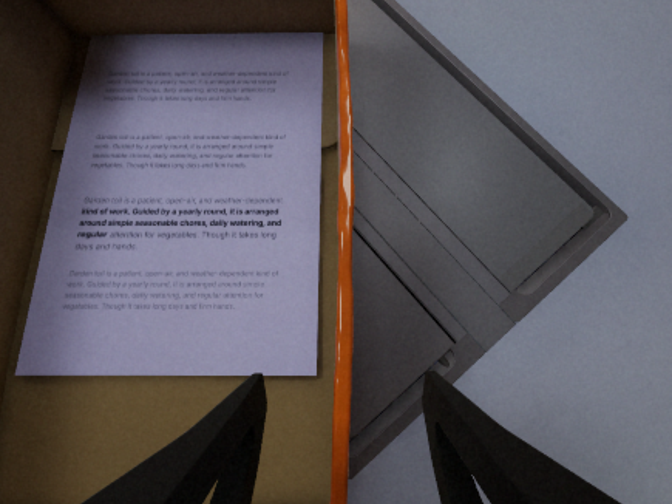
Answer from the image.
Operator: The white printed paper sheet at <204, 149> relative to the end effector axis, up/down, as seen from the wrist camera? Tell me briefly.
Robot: 52 millimeters up in the tool frame.
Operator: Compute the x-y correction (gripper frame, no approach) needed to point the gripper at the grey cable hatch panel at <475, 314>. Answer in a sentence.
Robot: Move 103 millimeters right and 64 millimeters down.
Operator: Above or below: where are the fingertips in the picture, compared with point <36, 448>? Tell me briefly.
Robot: In the picture, the fingertips are above point <36, 448>.
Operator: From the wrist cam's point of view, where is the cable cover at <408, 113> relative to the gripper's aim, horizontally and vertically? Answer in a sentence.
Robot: It needs 60 millimeters right and 78 millimeters up.
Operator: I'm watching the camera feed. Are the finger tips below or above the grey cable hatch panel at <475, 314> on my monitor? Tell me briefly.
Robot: In the shot, the finger tips are below the grey cable hatch panel at <475, 314>.
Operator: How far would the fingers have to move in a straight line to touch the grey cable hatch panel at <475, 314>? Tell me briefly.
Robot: approx 185 millimeters
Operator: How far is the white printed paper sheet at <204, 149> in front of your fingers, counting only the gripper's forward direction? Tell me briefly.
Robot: About 211 millimeters along the axis.
